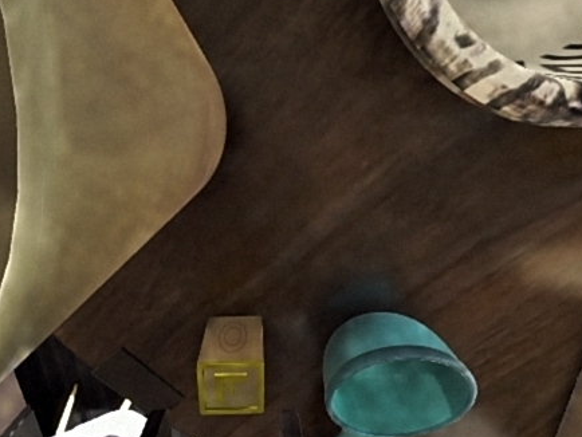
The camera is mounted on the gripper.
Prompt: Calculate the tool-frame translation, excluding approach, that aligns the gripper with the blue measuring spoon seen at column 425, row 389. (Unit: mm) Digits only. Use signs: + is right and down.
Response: (98, 10)

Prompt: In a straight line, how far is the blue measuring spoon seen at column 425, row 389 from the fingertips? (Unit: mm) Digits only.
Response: 101

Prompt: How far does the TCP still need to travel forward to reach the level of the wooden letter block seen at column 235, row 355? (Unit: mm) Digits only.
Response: 14

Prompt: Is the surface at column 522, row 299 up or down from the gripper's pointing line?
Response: up

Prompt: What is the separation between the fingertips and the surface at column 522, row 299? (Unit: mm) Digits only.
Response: 164

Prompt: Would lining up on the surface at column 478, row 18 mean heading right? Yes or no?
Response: yes

